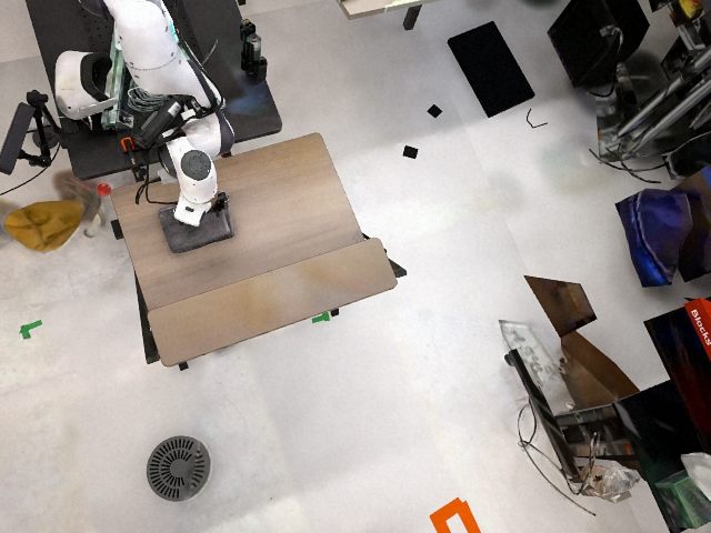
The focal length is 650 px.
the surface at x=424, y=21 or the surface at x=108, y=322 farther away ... The surface at x=424, y=21.
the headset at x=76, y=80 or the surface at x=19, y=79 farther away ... The surface at x=19, y=79.
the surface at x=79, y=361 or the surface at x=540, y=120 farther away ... The surface at x=540, y=120.
